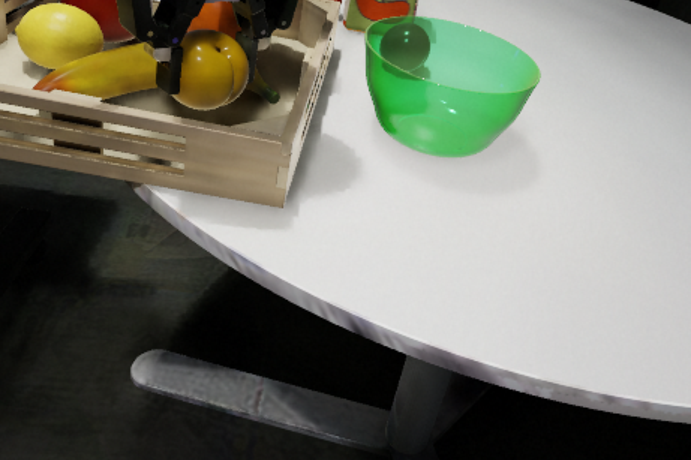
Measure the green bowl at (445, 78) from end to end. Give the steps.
Actual size ≈ 12.9 cm
Edges: (365, 62), (518, 113)
Size in pixels = √((518 - 365)² + (113 - 62)²) = 161 px
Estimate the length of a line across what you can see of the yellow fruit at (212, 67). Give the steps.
Actual size ≈ 5.9 cm
Edges: (207, 109), (218, 31)
Size in pixels = √((218 - 207)² + (109 - 31)²) = 79 px
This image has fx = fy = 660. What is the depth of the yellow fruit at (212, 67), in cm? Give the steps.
Distance = focal length × actual size / size in pixels = 660 × 5.9 / 79 = 49.3 cm
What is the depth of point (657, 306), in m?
0.457
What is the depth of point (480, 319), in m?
0.407
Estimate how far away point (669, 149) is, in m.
0.687
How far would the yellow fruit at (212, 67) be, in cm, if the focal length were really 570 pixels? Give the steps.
Distance = focal length × actual size / size in pixels = 570 × 5.9 / 79 = 42.6 cm
